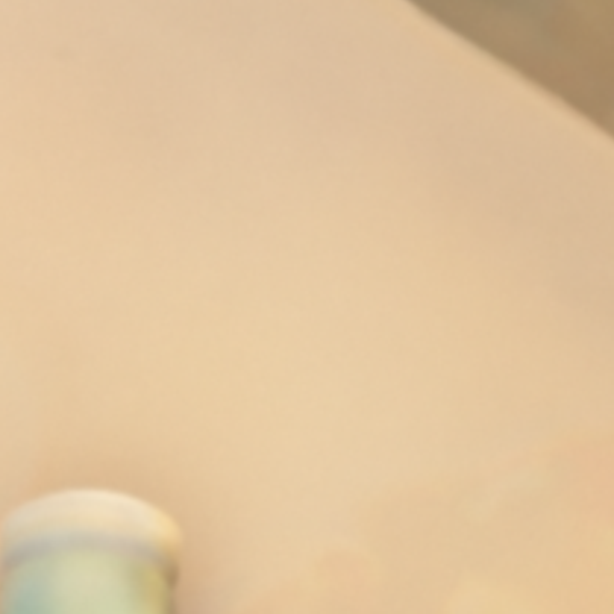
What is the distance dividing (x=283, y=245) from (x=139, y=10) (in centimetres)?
4.8

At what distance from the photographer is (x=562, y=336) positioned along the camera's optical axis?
17.0cm

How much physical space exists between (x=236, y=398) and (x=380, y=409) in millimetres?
17

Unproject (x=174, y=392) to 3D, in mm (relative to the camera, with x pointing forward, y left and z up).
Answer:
(159, 15, -10)

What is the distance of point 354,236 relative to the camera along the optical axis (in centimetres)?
17.7

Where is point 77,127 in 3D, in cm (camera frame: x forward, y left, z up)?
(18.5, 3.1, 2.4)

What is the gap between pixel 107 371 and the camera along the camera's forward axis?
16.0cm

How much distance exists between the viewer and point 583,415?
163 millimetres

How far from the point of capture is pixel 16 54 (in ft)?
0.635

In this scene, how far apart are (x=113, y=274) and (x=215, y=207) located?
0.018m

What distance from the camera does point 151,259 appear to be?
172 millimetres

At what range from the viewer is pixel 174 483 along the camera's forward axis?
0.151 meters

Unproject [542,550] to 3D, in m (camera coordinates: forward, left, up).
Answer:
(0.151, -0.025, -0.026)

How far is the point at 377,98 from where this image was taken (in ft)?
0.624

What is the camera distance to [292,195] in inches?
7.11
